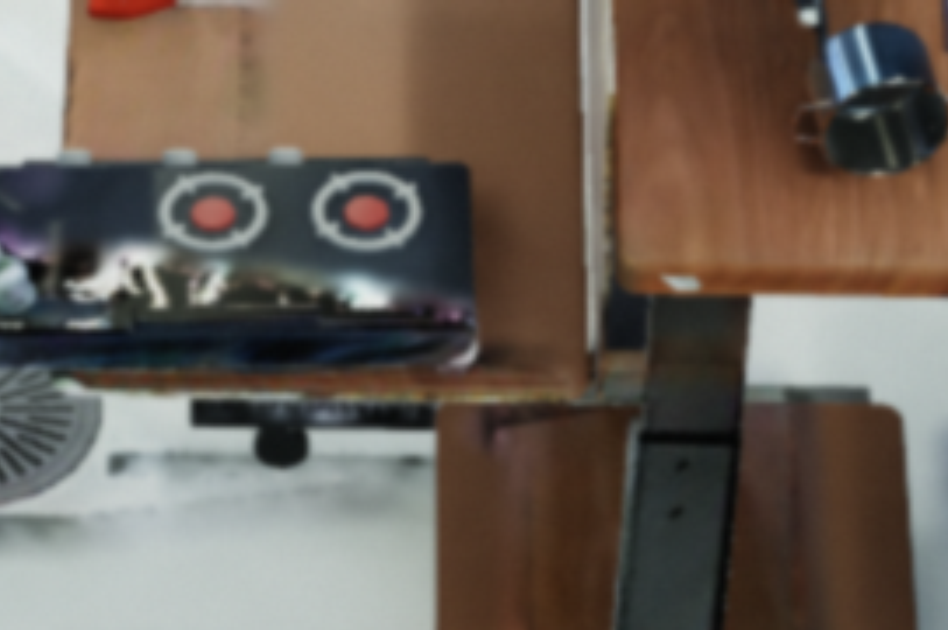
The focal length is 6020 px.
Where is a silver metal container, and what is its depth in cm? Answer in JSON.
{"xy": [879, 110], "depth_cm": 444.6}
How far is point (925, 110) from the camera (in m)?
4.417
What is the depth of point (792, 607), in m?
5.065
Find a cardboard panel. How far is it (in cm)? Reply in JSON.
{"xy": [603, 134], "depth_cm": 429.5}
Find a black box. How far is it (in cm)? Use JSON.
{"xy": [232, 236], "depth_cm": 449.2}
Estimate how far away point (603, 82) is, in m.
4.293
